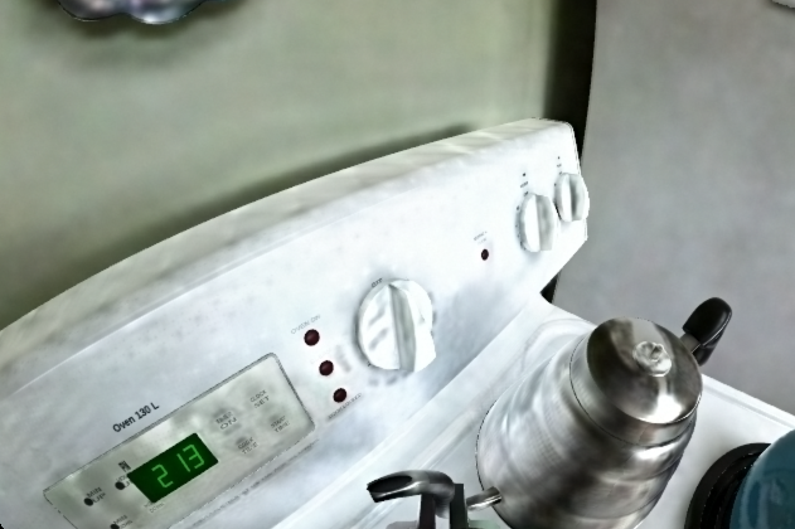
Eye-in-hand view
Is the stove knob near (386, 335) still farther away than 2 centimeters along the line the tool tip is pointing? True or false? true
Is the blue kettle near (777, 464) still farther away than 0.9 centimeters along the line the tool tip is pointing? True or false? true
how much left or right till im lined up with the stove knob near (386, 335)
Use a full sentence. The left/right gap between the gripper fingers and the stove knob near (386, 335) measures 2.8 centimeters left.
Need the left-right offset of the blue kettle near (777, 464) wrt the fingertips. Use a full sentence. For the fingers to line up with the blue kettle near (777, 464), the hand should shift 27.5 centimeters right.
